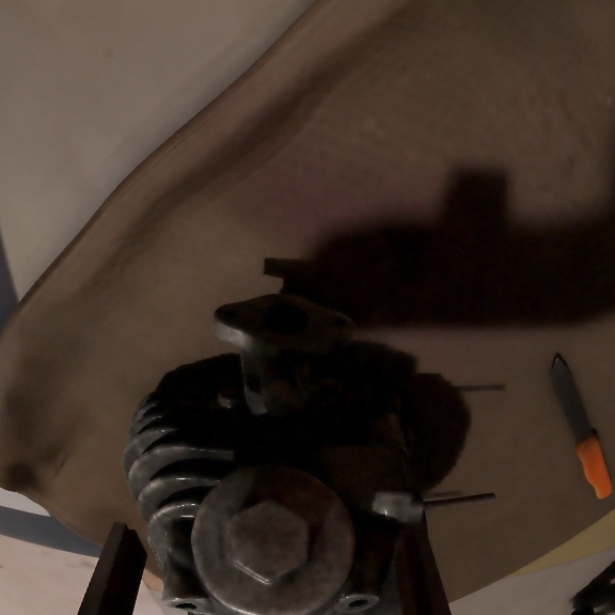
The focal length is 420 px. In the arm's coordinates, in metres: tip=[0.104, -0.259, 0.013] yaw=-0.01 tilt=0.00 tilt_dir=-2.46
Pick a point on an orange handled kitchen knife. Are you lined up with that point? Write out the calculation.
Orange handled kitchen knife: pixel (599, 481)
Going straight down, the gripper lands at: (276, 399)
Error right in the image ≈ 0.256 m
Error up in the image ≈ -0.137 m
Image right, in the arm's axes = (cos(yaw), sin(yaw)) = (cos(-0.01), sin(-0.01)) = (1.000, -0.010)
Image up, in the arm's axes = (-sin(yaw), cos(yaw)) = (0.010, 1.000)
Move = error right · image right + error up · image up = 0.256 · (1.000, -0.010) + (-0.137) · (0.010, 1.000) = (0.255, -0.140) m
Goal = tip + move = (0.104, -0.259) + (0.255, -0.140) = (0.359, -0.399) m
Distance to move = √(0.255² + (-0.140)²) = 0.291 m
Lined up (within 0.02 m)? 0.291 ≥ 0.02, so no
